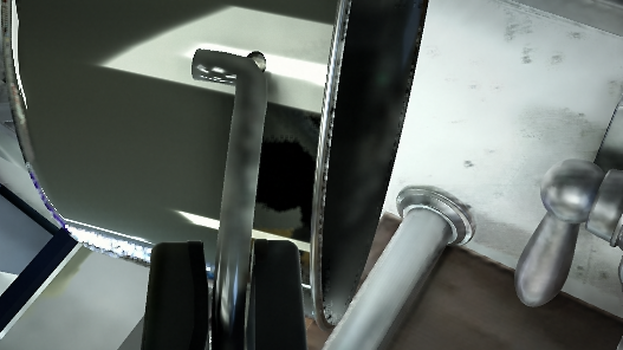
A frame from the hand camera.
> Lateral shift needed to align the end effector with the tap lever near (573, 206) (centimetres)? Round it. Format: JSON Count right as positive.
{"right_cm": 13}
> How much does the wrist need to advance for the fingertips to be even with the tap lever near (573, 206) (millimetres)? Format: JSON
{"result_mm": 149}
